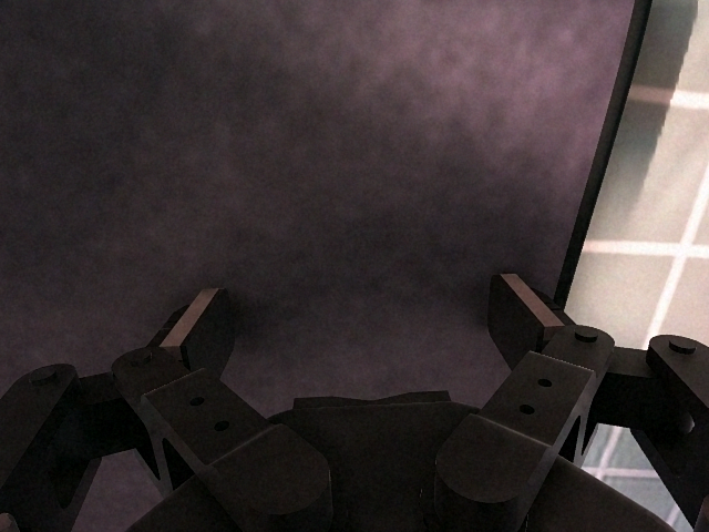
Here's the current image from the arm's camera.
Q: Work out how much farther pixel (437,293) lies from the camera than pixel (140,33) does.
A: Pixel (437,293) is farther by 3.1 centimeters.
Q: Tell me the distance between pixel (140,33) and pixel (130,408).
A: ~9.4 centimeters
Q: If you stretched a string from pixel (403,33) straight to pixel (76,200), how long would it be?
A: About 10.5 centimeters apart.
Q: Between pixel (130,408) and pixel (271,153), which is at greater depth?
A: That's pixel (271,153).
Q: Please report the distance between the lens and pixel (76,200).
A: I'd say 13.5 centimeters.
